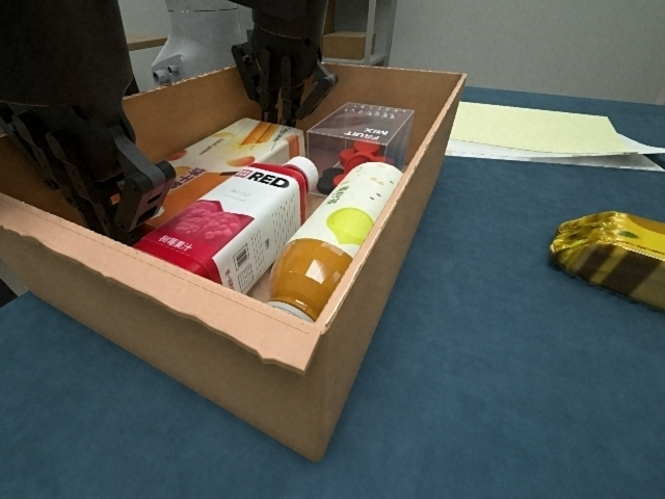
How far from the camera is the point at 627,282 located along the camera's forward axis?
0.24 m

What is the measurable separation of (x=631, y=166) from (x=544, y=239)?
0.24 meters

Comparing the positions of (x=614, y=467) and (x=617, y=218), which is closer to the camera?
(x=614, y=467)

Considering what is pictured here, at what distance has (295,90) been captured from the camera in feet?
1.17

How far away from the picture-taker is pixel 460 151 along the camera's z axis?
453 millimetres

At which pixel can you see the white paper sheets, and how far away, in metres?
[618,163], 0.433 metres

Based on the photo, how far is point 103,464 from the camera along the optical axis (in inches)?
5.84

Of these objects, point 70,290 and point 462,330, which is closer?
point 70,290

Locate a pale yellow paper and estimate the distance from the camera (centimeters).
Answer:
(493,121), 54.8 centimeters

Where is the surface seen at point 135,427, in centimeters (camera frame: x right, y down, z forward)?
(-11.0, 9.9, 16.2)

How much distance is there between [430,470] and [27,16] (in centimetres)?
26.4

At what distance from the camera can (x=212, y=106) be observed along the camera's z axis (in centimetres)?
34.4

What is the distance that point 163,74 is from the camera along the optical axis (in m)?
0.51

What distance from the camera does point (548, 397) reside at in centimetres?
18.9

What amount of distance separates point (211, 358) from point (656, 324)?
0.980 feet

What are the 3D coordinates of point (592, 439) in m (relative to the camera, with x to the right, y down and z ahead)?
(0.137, 0.101, 0.174)

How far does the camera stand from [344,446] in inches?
6.40

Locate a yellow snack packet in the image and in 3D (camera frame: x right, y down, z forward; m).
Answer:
[650,277], at (0.222, 0.019, 0.233)

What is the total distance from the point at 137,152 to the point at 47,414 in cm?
15.9

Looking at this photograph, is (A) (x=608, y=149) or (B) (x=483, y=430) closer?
(B) (x=483, y=430)
